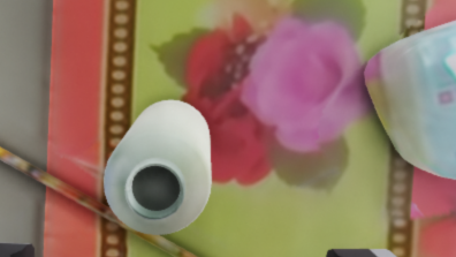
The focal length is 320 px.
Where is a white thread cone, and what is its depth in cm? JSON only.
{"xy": [166, 142], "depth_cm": 13.8}
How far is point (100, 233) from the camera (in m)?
0.24
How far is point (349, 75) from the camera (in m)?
0.24
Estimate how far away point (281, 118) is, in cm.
24.5
